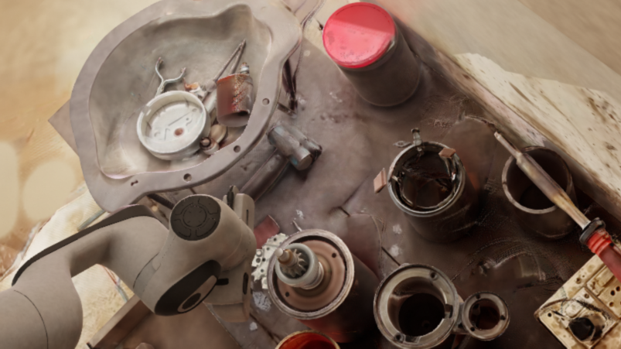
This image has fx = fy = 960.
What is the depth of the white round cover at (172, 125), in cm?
164.0
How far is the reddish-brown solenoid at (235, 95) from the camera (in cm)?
164.8
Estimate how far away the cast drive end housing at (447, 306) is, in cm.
133.0
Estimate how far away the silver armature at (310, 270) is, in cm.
142.0
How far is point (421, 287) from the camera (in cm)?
137.2
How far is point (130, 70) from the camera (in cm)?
170.6
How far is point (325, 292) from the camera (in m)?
1.398
